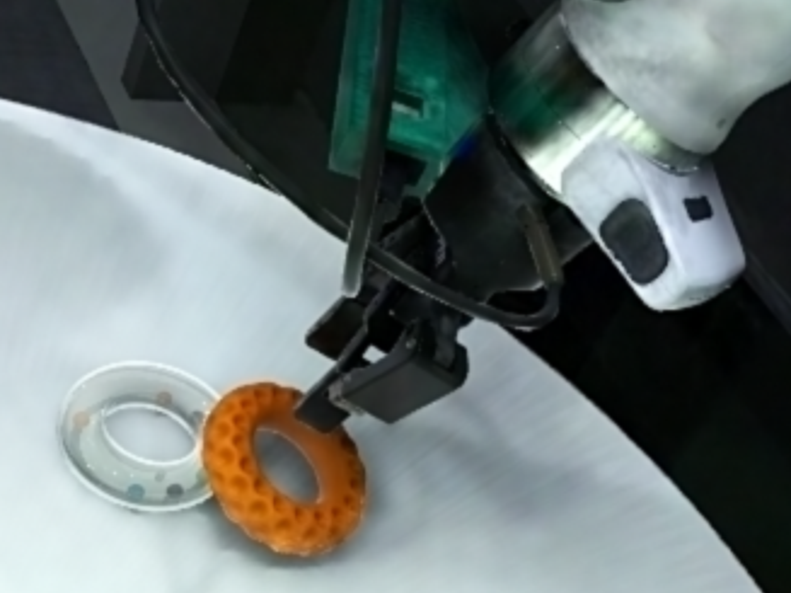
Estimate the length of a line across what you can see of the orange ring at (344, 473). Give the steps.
Actual size ≈ 8.8 cm
Opposite edges: (210, 410), (355, 528)
Size in pixels = sqrt((355 - 210)^2 + (528 - 410)^2) = 187 px
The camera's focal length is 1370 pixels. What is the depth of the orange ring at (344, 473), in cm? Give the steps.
Depth = focal length * actual size / size in pixels = 1370 * 8.8 / 187 = 64.5 cm
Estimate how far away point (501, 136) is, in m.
0.560
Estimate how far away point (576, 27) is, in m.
0.524
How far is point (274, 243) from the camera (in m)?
0.810
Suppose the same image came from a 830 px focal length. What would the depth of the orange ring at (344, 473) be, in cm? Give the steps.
Depth = focal length * actual size / size in pixels = 830 * 8.8 / 187 = 39.1 cm
